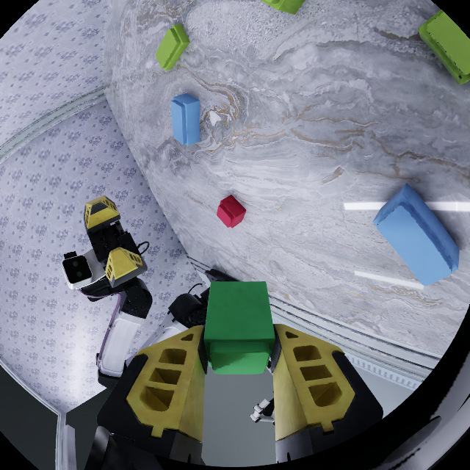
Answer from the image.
How far should you strafe to line up with the blue toy brick at (391, 221) (centimeters)? Just the number. Count right as positive. +9
How far should you strafe to line up with the long lime green toy brick at (178, 37) (centimeters)? Just the number. Use signs: + is right. -6
The gripper tips — how far from the red toy brick at (230, 214) (centimeters)? Just the number. 18
How far ahead, along the approach direction, is the long lime green toy brick at (178, 37) from the gripper fingers (centimeters)? Just the number. 17
